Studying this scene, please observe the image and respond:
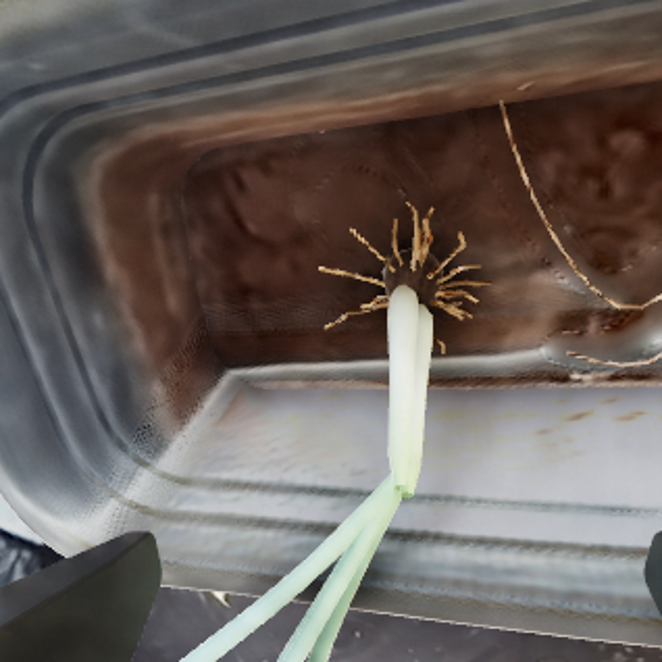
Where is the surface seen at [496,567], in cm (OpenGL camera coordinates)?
(4.2, -6.0, -12.9)

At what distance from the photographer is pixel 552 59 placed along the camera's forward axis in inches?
5.31

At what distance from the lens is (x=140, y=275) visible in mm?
199

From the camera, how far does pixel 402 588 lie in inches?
5.16

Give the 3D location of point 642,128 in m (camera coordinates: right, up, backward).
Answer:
(0.088, 0.054, -0.161)

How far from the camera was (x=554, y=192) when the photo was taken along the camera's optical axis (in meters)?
0.17

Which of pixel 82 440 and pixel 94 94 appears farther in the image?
pixel 82 440

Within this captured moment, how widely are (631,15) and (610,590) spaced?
0.12m

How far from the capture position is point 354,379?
211mm

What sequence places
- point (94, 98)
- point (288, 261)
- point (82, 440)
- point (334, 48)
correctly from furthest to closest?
point (288, 261) > point (82, 440) > point (94, 98) > point (334, 48)

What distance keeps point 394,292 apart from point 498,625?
0.10m

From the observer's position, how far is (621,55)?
13.5 cm

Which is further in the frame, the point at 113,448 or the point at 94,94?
the point at 113,448

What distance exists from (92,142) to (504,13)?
0.368ft

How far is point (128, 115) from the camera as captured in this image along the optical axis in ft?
0.52

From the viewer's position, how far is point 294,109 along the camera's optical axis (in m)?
0.16

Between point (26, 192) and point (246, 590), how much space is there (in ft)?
0.41
